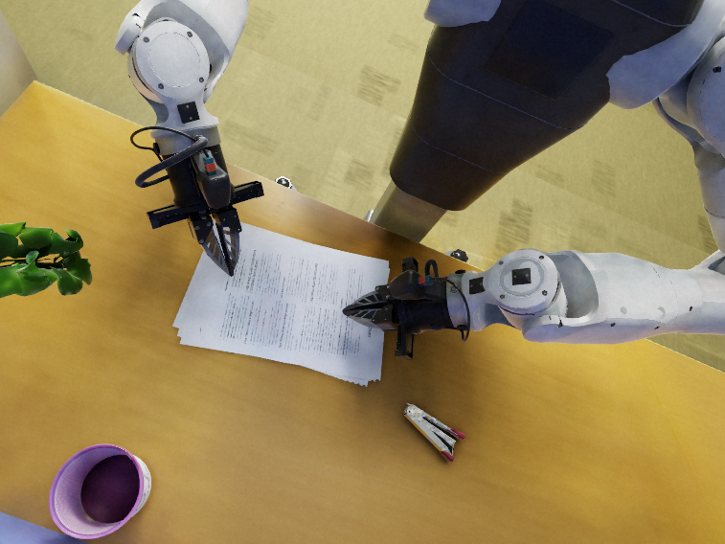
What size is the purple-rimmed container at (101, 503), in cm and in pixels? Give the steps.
Actual span: about 8.8 cm
Edge pixels: (67, 461), (127, 521)
Span in the image = sqrt((127 - 67)^2 + (521 - 461)^2) = 85 px
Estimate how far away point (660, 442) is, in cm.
74.0
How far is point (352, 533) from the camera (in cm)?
58.3
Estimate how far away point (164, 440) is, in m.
0.578
